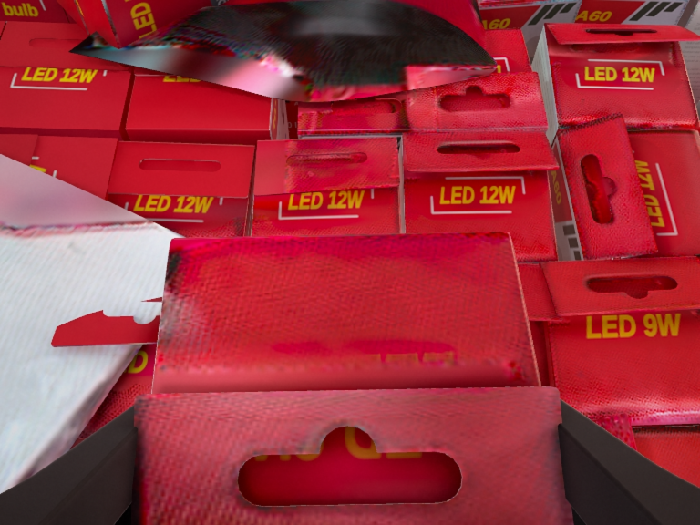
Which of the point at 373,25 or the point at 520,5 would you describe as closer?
the point at 373,25

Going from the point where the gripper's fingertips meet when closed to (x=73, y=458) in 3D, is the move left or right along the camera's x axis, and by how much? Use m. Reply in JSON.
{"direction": "left", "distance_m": 0.034}

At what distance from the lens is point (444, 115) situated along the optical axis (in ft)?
0.92

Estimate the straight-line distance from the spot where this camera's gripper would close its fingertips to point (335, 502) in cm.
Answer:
2.2

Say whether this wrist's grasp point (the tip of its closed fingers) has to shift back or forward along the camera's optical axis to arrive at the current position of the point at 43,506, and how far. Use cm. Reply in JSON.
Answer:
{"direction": "back", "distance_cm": 4.4}

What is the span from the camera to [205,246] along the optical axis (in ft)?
0.39

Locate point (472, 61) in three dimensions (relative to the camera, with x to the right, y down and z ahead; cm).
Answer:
(5.1, -8.3, 28.6)

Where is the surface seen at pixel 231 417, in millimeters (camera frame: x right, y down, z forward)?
(-17, 22, 97)

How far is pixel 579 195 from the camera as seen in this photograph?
0.26 meters

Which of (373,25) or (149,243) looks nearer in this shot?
(149,243)

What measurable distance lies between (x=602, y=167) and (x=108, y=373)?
192 millimetres

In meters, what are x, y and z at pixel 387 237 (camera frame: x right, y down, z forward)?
(0.007, -0.004, 0.121)

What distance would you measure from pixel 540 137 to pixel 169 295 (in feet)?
0.65

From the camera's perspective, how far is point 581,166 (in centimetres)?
27.0

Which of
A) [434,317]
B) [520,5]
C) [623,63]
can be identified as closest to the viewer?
[434,317]

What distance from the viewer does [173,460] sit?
0.10 meters

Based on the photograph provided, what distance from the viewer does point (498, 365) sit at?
0.11m

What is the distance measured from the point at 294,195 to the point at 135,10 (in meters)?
0.10

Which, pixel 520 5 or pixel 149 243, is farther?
pixel 520 5

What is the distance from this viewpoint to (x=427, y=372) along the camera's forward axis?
0.11 metres

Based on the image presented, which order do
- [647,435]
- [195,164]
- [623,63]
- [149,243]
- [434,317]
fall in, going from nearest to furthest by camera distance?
[434,317], [647,435], [149,243], [195,164], [623,63]

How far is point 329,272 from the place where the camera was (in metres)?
0.12

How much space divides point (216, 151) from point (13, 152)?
7.8 centimetres

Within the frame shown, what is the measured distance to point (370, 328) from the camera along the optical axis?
0.11 m

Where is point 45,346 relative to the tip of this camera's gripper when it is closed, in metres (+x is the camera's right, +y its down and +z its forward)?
(-0.098, 0.001, 0.105)

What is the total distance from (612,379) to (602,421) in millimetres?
23

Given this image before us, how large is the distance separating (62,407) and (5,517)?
0.498 ft
